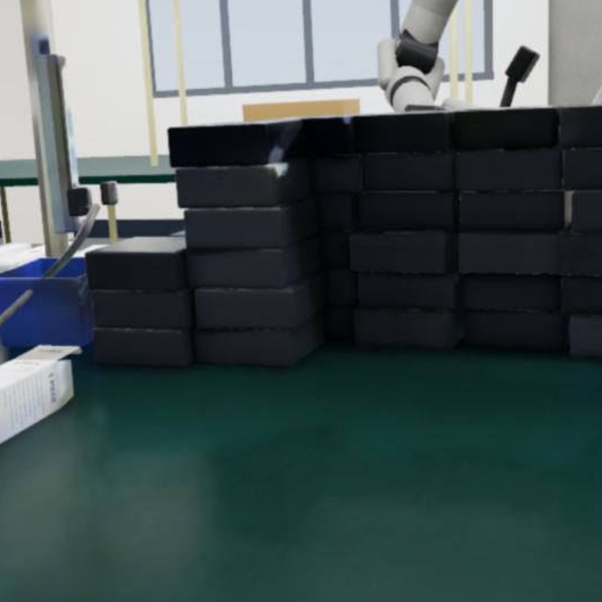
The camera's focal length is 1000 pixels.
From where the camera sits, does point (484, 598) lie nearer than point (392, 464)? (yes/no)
yes
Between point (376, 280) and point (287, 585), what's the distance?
About 501 mm.
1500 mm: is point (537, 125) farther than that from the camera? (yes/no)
no
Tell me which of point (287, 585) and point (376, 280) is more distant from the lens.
Point (376, 280) sits farther back.
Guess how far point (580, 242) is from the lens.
About 892 mm from the camera.
